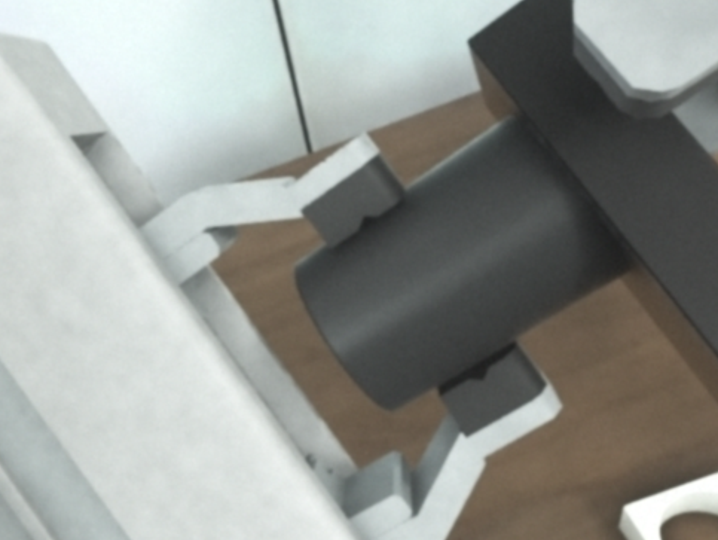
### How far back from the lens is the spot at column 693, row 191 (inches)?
5.2 inches

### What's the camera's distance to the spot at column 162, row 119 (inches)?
19.2 inches

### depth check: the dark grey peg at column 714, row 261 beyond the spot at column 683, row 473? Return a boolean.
False

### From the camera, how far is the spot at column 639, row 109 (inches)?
4.4 inches

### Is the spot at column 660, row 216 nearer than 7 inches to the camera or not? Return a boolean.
True

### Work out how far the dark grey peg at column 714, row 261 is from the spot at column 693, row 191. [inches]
0.4 inches

